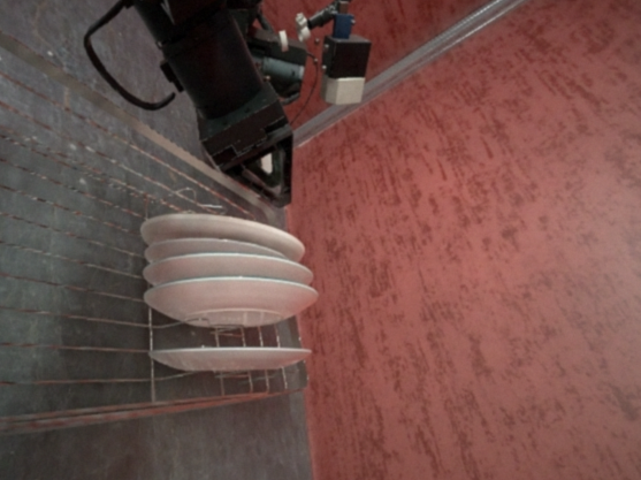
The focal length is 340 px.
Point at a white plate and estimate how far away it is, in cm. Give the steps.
Pixel: (271, 237)
Edge pixels: (141, 225), (302, 243)
Span in the image = sqrt((302 - 141)^2 + (243 - 225)^2) = 162 px
Real span ≈ 17.8 cm
Depth = focal length * real span / span in the image = 340 * 17.8 / 162 = 37.4 cm
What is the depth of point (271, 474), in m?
0.515
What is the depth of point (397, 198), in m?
0.749
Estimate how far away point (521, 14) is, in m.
0.759
